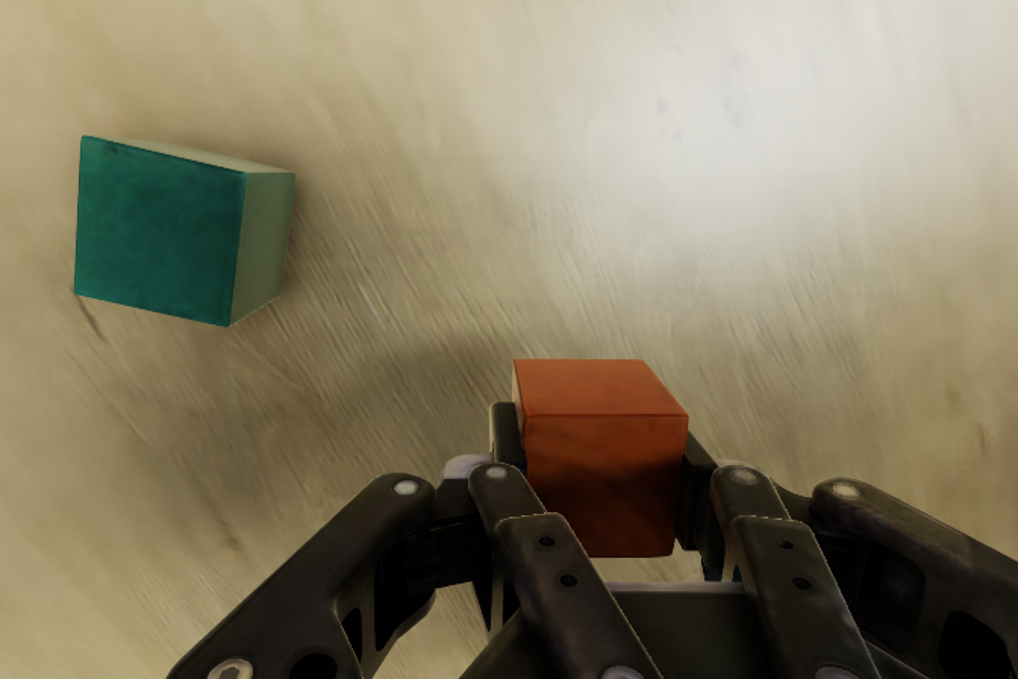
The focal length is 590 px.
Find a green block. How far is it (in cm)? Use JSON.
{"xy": [231, 234], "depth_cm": 18.3}
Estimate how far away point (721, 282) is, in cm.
23.7
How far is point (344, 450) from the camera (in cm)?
25.8
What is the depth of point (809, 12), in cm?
21.1
